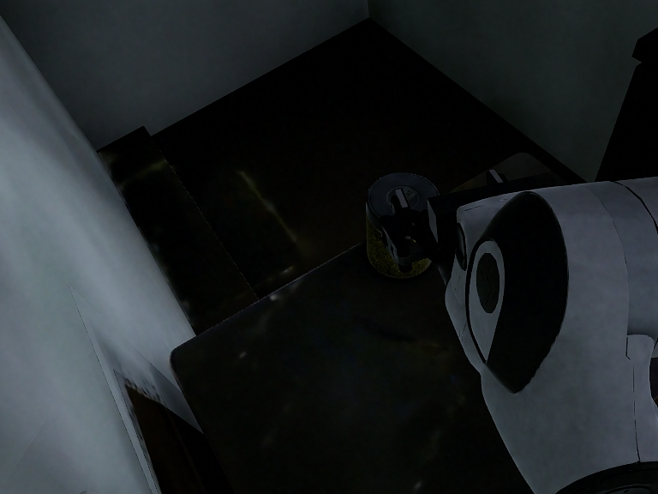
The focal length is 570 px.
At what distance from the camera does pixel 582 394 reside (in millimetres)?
276

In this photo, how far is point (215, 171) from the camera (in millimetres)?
2029

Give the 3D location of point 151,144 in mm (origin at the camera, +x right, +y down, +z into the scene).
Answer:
(-644, -371, 2071)

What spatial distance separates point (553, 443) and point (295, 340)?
17.29 inches

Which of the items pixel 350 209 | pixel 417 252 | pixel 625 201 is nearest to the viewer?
pixel 625 201

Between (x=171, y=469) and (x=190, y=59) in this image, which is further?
(x=190, y=59)

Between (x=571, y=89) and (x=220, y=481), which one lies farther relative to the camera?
(x=571, y=89)

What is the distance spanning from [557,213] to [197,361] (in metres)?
0.520

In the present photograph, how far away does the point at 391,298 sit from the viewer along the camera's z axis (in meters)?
0.730

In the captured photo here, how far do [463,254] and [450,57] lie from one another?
1792mm

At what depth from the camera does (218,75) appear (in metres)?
2.176

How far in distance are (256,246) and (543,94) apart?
3.231 feet

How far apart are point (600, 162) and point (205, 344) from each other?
1.376 m

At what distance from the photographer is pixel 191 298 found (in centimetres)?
166.8

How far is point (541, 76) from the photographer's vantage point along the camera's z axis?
1667 millimetres

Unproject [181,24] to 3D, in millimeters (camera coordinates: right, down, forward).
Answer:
(-506, -762, 1958)

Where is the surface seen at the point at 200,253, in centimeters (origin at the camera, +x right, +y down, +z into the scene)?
(-39.3, 2.0, 175.5)

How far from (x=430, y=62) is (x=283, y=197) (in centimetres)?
79.4

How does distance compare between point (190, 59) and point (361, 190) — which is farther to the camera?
point (190, 59)

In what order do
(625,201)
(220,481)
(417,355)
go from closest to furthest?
(625,201) < (417,355) < (220,481)

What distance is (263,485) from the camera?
23.56 inches

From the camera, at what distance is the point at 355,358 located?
68.1cm

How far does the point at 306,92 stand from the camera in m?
2.185
